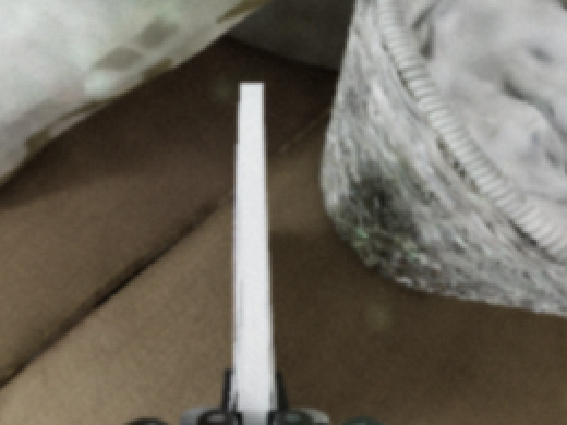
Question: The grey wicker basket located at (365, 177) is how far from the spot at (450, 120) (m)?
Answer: 0.121 meters.

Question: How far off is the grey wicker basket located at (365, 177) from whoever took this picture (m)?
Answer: 0.297 meters.

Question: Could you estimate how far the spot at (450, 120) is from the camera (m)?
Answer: 0.177 meters.

